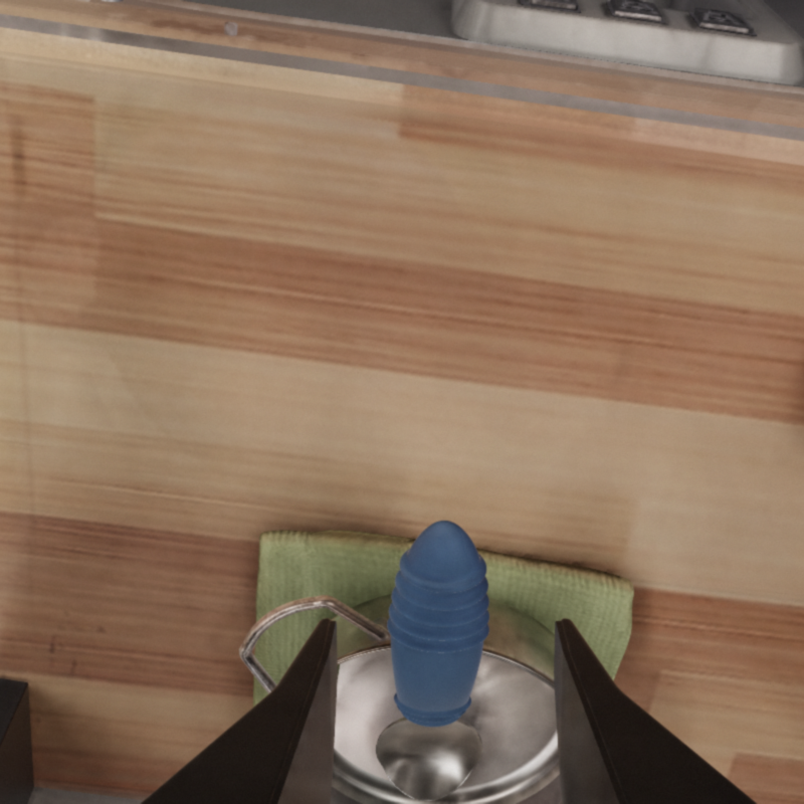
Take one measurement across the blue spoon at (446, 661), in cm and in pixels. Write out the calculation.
Physical size ≈ 2.2 cm
Edges: (392, 658), (480, 663)
Size in the image = √((480 - 392)² + (663 - 658)²) = 88 px
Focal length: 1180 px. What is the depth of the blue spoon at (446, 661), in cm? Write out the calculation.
Distance from the camera = focal length · physical size / size in the image = 1180 · 2.2 / 88 = 29.5 cm
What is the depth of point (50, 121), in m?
0.273
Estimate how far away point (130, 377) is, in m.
0.307
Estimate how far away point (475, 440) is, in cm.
31.5
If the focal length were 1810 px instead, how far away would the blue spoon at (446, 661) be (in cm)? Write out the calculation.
Distance from the camera = focal length · physical size / size in the image = 1810 · 2.2 / 88 = 45.3 cm
